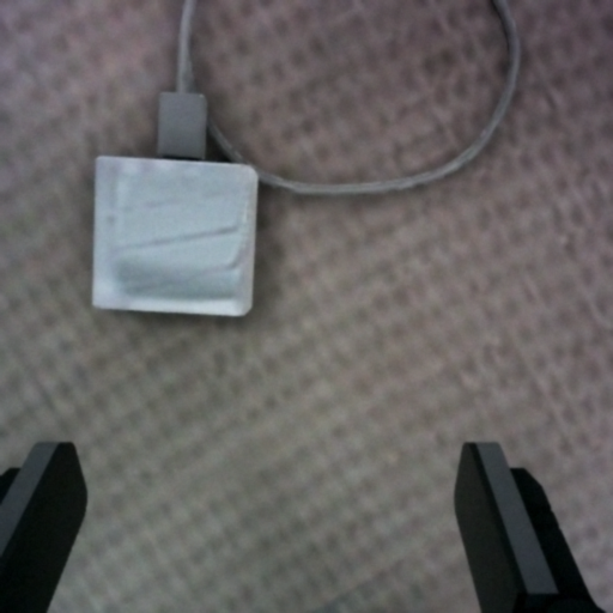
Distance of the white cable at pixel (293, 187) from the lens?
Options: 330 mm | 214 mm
214 mm

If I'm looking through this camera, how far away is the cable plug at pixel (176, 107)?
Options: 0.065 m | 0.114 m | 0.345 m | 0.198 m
0.198 m

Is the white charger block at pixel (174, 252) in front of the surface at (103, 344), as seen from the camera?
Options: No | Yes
Yes

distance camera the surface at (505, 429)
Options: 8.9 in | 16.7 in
8.9 in

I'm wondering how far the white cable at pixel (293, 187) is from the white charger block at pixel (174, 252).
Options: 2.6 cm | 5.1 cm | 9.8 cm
5.1 cm

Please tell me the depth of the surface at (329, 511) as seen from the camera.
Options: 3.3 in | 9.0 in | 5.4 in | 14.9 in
9.0 in

